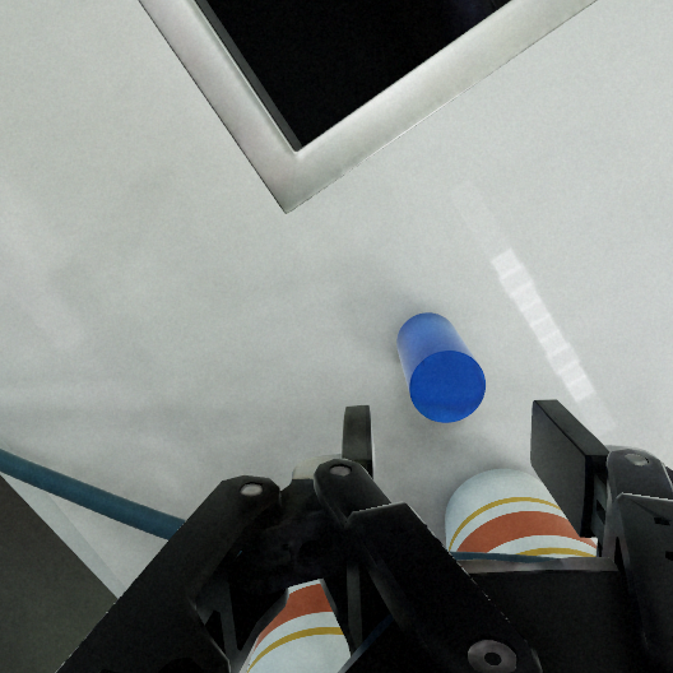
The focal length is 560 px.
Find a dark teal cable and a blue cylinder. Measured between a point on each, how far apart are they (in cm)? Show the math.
Dark teal cable: pixel (123, 513), depth ≈ 21.1 cm
Blue cylinder: pixel (436, 365), depth ≈ 21.2 cm
Offset across the image ≈ 13.0 cm
Depth offset = 21.2 - 21.1 = 0.1 cm
Total distance = √(offset across the image² + depth offset²) = √(13.0² + 0.1²) = 13.0 cm
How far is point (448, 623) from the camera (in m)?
0.072
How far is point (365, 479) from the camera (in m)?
0.116
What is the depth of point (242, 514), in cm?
10.6
